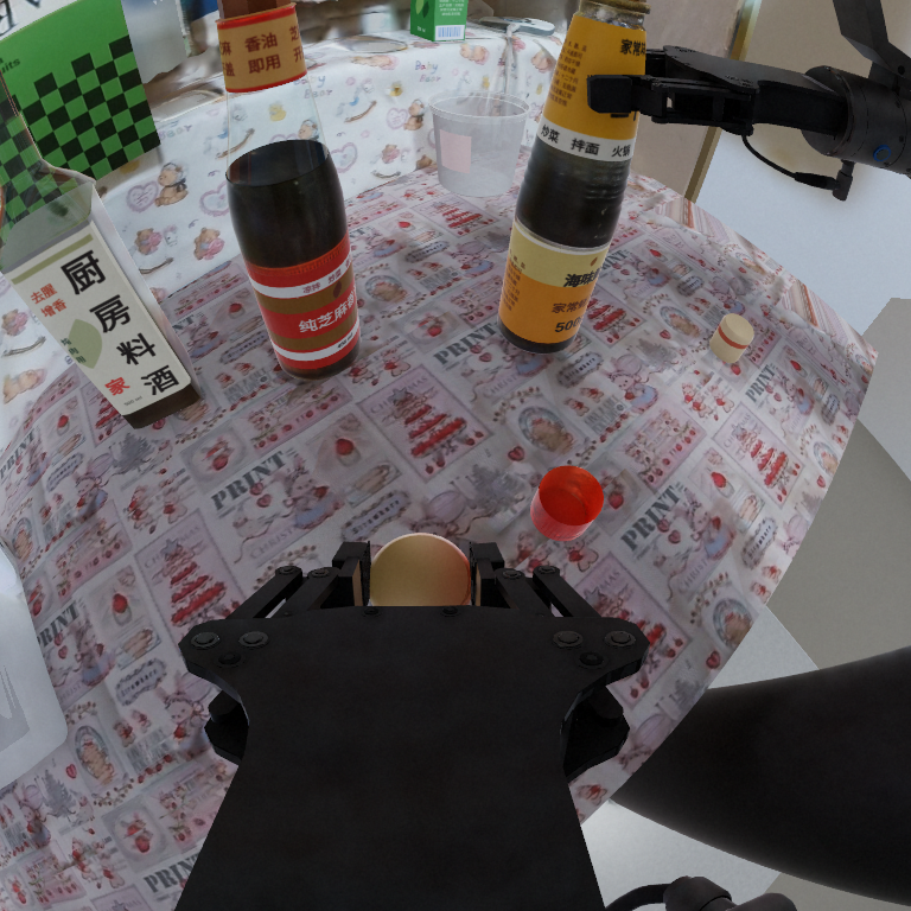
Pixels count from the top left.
State the distance between the gripper fingertips and the clear cooking wine bottle at <83, 267>. (in meters) Round it. Digits only. Answer: 0.22
Say whether the translucent plastic cup is less than 0.85 metres from the pincer tips. Answer yes or no. Answer: yes
Is the separation between the yellow-labeled sauce bottle at <560, 262> and the tool tip below 0.13 metres? Answer yes or no. Answer: no
